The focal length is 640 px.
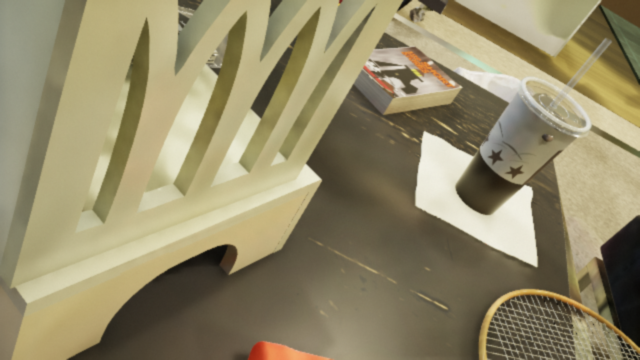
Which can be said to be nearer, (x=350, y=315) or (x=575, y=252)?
(x=350, y=315)

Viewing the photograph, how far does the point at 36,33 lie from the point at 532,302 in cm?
59.2

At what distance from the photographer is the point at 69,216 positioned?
0.325m

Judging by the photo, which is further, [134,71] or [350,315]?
[350,315]

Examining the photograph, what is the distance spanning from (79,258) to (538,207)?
658 mm

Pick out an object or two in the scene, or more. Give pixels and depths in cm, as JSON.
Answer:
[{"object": "orange badminton racket", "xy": [614, 329], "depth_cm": 73.1}, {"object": "white paper napkin", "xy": [431, 185], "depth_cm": 77.5}, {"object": "book", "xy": [404, 75], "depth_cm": 89.9}, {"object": "drinking straw", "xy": [600, 50], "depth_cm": 66.2}, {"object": "disposable drink cup", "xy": [512, 141], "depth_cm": 71.3}]

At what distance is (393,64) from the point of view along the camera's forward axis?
90.9 centimetres

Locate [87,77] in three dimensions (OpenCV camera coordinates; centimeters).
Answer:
(-9.5, -4.2, 26.3)

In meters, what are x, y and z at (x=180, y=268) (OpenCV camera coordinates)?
(-0.111, 0.071, 0.514)

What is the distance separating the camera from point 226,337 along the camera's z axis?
487 mm

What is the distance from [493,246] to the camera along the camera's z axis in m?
0.740

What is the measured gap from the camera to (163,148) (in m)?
0.467

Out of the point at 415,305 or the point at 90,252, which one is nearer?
the point at 90,252

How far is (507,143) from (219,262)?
361mm

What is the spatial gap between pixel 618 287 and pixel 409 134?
0.675m

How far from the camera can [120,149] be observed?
0.327 meters

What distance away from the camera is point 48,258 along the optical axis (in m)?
0.339

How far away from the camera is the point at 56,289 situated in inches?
13.60
